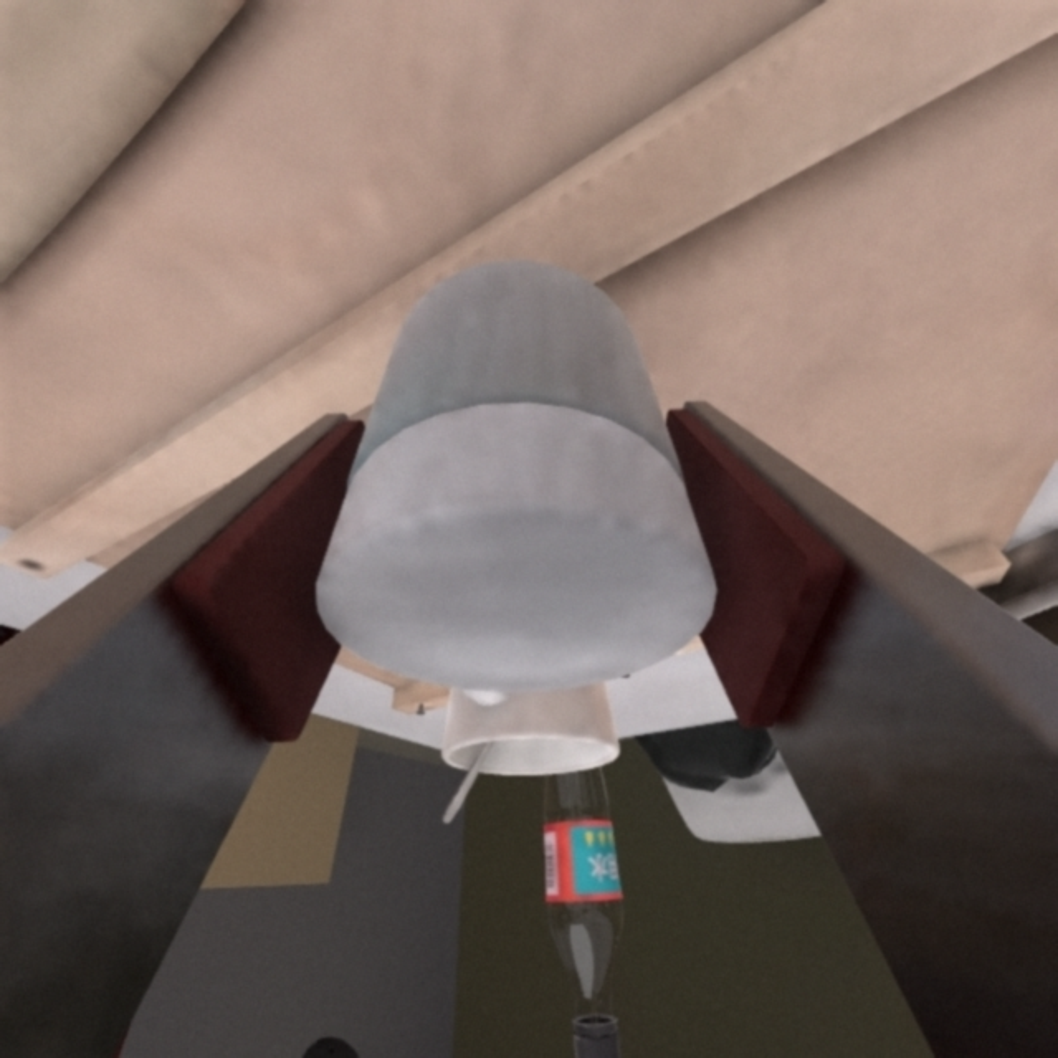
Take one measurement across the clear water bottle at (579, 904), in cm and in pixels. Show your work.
Actual size ≈ 6.0 cm
Opposite edges: (545, 909), (622, 898)
Size in the image = √((622 - 545)² + (909 - 898)²) = 78 px
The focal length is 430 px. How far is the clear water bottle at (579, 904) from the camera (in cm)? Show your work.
Distance from the camera = focal length × actual size / size in the image = 430 × 6.0 / 78 = 33.1 cm
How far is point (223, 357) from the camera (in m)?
0.14
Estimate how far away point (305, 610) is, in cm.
5.0
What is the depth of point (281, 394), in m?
0.14
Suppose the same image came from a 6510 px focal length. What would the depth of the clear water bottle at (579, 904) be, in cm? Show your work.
Distance from the camera = focal length × actual size / size in the image = 6510 × 6.0 / 78 = 500.8 cm
